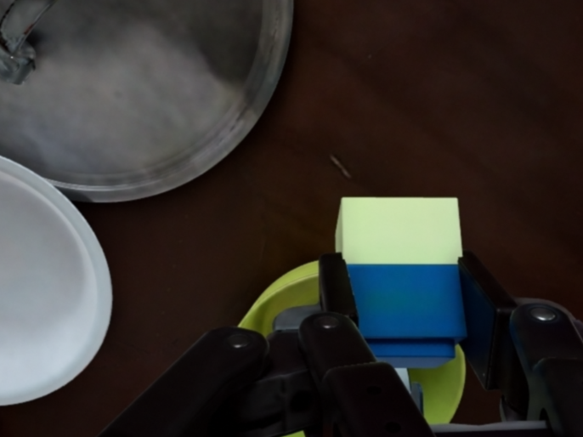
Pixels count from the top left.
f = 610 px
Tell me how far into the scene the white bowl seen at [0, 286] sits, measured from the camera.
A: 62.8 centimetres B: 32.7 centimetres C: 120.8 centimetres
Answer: B
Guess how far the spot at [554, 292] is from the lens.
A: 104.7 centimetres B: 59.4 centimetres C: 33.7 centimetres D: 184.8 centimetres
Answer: C
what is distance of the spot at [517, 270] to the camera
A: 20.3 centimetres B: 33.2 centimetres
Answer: B
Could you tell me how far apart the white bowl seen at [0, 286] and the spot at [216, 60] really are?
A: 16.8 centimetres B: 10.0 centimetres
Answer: A
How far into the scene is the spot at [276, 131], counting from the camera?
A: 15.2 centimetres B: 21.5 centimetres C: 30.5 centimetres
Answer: C
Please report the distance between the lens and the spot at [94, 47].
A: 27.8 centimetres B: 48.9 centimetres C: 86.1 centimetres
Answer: A
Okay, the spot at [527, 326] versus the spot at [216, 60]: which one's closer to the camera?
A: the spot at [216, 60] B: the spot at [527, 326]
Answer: B
